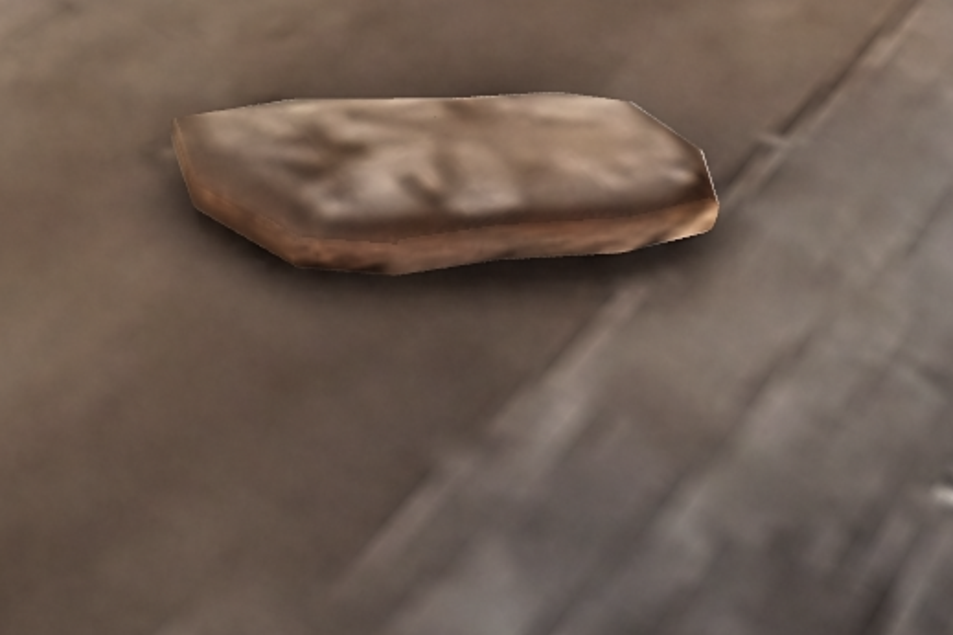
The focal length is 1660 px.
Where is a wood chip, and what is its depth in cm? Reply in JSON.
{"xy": [425, 161], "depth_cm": 14.0}
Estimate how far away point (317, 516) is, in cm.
12.3
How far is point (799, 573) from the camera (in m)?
0.127
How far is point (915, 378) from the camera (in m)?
0.145
